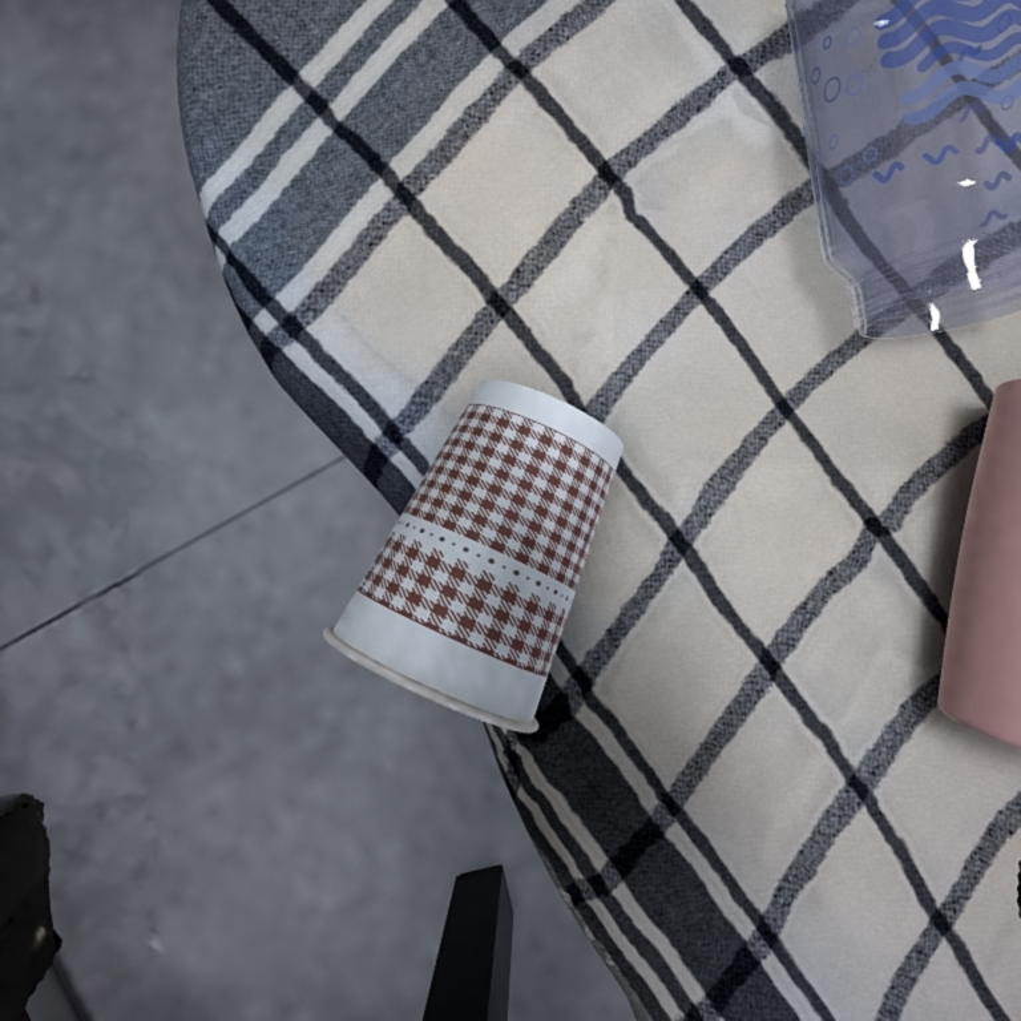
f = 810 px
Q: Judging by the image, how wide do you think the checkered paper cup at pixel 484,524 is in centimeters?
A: ~5.8 cm
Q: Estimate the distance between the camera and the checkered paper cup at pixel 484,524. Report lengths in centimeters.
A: ~23.3 cm
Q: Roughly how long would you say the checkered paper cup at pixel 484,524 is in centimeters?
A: ~9.4 cm
